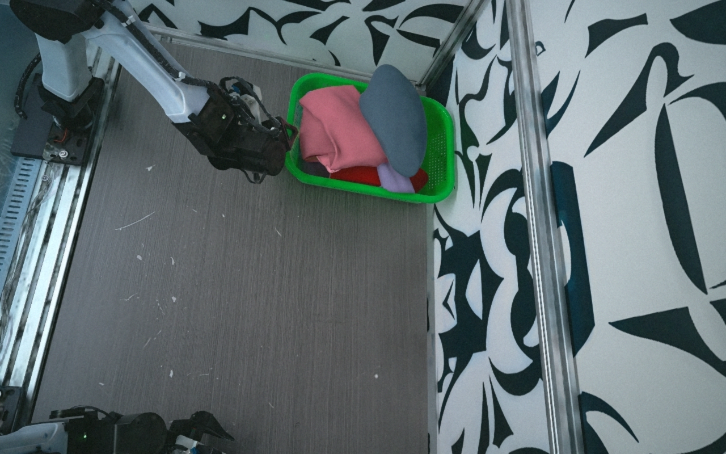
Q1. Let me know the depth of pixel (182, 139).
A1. From the lens, pixel (182, 139) is about 104.5 centimeters away.

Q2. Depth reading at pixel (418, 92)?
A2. Looking through the camera, pixel (418, 92) is about 125.1 centimeters away.

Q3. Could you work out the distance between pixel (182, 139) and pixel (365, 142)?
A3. Going straight from pixel (182, 139) to pixel (365, 142) covers 39.8 centimeters.

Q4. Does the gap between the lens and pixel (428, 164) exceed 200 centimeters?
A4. No.

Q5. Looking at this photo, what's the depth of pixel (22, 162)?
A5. Along the camera's viewing axis, pixel (22, 162) is 94.4 centimeters out.

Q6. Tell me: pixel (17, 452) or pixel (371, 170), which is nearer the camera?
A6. Measured from the camera, the closer of pixel (17, 452) and pixel (371, 170) is pixel (17, 452).

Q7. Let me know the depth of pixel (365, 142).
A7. In this image, the depth of pixel (365, 142) is roughly 98.2 centimeters.

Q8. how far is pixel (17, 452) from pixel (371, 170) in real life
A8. The distance of pixel (371, 170) from pixel (17, 452) is about 71.9 centimeters.

